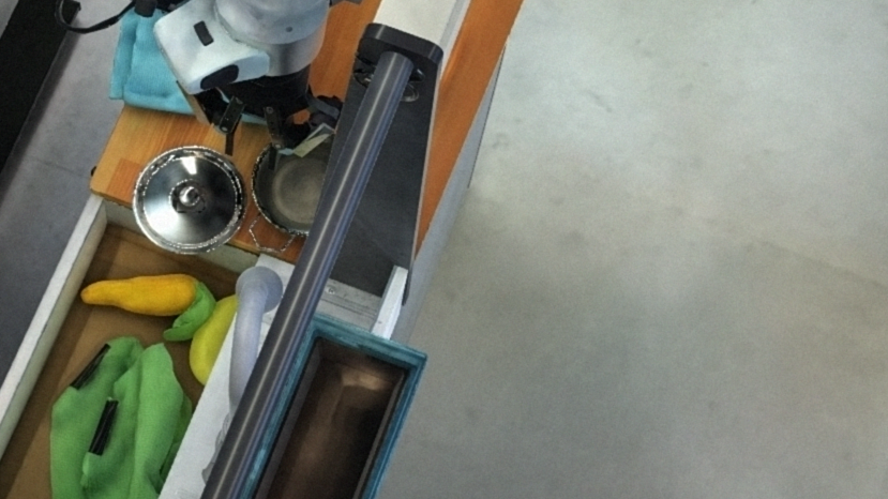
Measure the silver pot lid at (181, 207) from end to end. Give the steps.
Actual span ≈ 9.8 cm
Endpoints: (149, 239), (229, 160)
Apparent span = sqrt((229 - 149)^2 + (239 - 160)^2) = 112 px
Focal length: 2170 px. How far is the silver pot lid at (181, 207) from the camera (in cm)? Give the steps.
Depth = focal length * actual span / apparent span = 2170 * 9.8 / 112 = 189.9 cm
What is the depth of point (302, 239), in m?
1.868
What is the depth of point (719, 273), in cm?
247.8
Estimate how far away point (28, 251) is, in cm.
245.2
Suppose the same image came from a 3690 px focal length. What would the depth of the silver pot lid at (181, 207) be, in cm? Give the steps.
Depth = focal length * actual span / apparent span = 3690 * 9.8 / 112 = 322.9 cm
